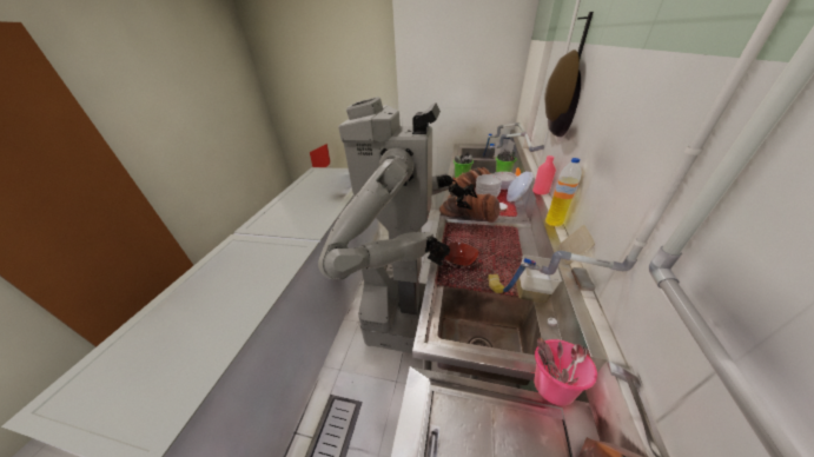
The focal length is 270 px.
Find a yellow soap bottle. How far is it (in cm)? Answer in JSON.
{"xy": [560, 199], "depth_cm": 125.6}
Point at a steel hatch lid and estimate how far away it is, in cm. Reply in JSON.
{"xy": [465, 454], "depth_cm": 76.2}
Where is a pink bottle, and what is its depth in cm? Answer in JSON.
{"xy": [546, 173], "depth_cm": 153.6}
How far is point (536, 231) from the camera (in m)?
1.510
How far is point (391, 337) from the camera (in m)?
1.786
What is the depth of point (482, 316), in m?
1.393
